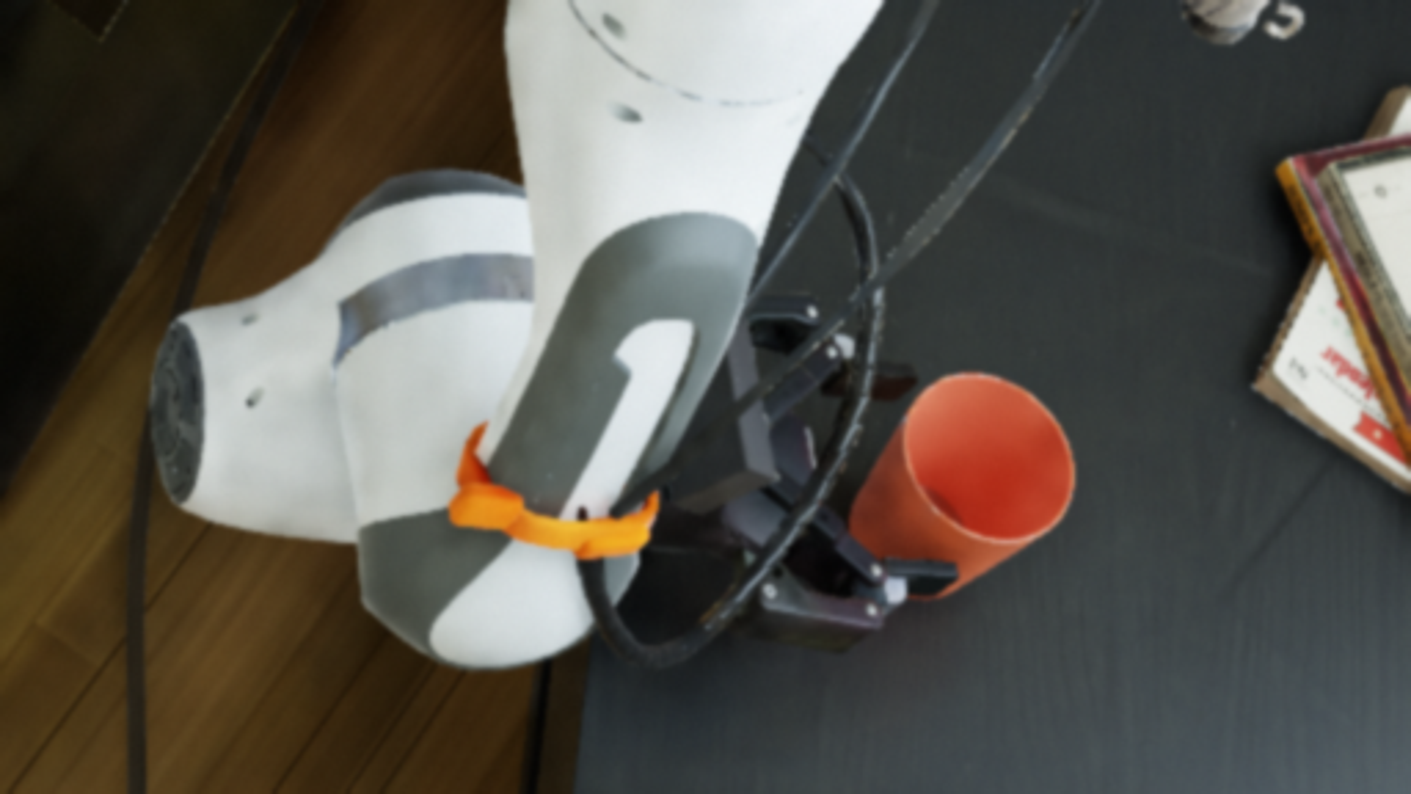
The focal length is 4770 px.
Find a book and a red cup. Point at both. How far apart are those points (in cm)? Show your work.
Book: at (1324, 359), depth ≈ 211.4 cm
Red cup: at (949, 492), depth ≈ 201.6 cm
Gap across the image ≈ 18.0 cm
Depth gap = 211.4 - 201.6 = 9.8 cm
Total distance = √(gap across the image² + depth gap²) = √(18.0² + 9.8²) = 20.5 cm
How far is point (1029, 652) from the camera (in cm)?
200.7
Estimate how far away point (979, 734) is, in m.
1.98
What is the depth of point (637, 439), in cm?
162.3
